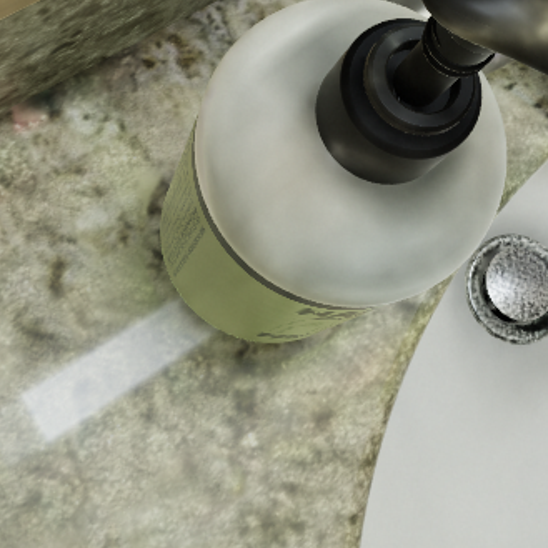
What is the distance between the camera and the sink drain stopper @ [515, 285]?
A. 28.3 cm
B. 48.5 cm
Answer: B
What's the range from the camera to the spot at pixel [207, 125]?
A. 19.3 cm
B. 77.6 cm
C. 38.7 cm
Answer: A
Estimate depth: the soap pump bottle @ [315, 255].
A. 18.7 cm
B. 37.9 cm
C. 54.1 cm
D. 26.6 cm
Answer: A
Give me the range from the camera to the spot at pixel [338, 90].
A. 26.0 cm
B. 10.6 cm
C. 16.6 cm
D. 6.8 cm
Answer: C
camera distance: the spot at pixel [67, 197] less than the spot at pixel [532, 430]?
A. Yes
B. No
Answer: A
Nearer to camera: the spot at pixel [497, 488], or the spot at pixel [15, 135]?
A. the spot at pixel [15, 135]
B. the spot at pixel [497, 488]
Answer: A
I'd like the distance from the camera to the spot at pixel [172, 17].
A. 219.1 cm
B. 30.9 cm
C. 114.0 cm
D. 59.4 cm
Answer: B
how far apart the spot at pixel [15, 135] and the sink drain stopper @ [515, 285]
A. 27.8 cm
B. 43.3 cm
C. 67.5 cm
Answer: A
